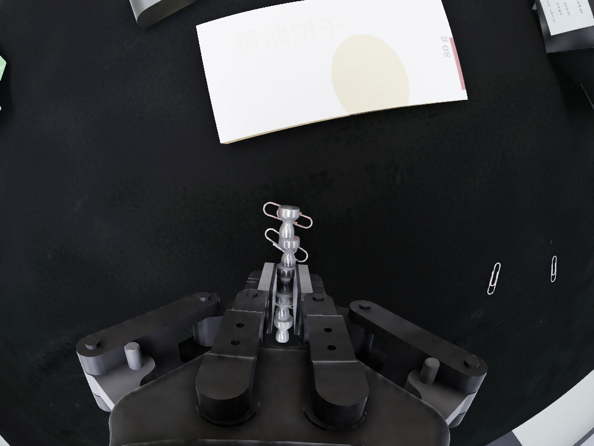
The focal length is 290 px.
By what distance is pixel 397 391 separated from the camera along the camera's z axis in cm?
6.5

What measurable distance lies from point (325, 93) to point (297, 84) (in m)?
0.02

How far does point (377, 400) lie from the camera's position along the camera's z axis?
6.2 cm

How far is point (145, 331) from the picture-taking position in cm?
8.0

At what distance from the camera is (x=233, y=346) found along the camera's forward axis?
0.238 ft

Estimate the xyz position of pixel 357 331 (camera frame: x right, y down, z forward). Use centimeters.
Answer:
(2.3, 4.2, 10.6)

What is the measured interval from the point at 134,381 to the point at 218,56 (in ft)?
0.51

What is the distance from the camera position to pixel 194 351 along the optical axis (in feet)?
0.34

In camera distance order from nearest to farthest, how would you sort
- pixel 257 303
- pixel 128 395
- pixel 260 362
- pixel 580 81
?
pixel 128 395 → pixel 260 362 → pixel 257 303 → pixel 580 81

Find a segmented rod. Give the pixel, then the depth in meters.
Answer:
(282, 316), 0.157 meters

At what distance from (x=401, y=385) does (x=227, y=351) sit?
0.06 meters

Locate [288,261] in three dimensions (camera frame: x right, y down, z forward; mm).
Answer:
(-4, 20, 150)

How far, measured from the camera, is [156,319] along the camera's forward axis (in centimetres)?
8.8

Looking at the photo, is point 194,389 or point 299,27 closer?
point 194,389

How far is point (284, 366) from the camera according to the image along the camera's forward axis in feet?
0.24

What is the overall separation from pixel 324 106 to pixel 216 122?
0.194 ft

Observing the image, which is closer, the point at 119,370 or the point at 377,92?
the point at 119,370

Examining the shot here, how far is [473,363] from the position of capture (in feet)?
0.23
